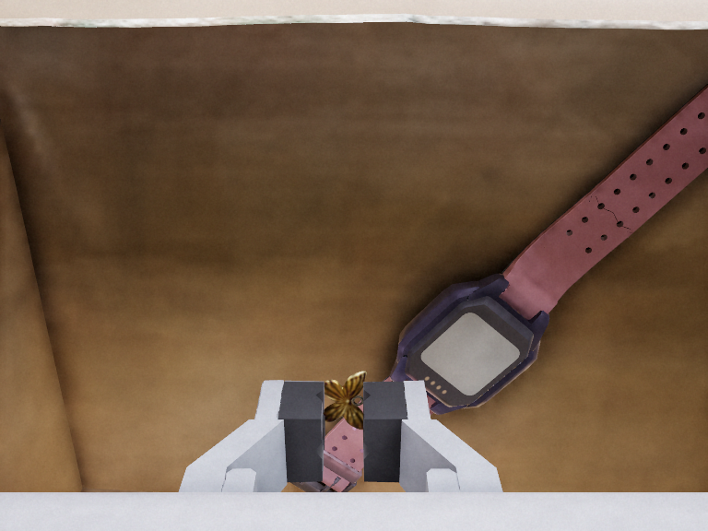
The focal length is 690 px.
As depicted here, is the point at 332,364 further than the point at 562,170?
Yes

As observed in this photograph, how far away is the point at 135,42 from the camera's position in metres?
0.227

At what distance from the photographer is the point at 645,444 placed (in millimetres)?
291

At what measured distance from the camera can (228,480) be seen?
130mm

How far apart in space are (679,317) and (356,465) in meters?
0.145

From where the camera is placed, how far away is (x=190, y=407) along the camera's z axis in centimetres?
29.6

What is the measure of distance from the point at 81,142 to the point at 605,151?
18.3cm

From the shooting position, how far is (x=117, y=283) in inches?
10.62

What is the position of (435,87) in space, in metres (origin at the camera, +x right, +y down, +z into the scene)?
(0.027, -0.059, 0.229)

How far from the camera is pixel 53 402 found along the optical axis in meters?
0.290

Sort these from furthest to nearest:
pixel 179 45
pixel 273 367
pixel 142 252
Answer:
1. pixel 273 367
2. pixel 142 252
3. pixel 179 45

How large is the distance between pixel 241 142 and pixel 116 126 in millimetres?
44

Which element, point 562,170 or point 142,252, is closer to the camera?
point 562,170

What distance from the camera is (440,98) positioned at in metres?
0.230

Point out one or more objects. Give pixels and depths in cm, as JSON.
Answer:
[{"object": "antique gold butterfly charm", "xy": [351, 408], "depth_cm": 16.7}]

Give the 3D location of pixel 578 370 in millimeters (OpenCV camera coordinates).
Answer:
(90, 42, 276)

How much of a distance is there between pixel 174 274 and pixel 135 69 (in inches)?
3.06

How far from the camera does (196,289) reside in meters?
0.269
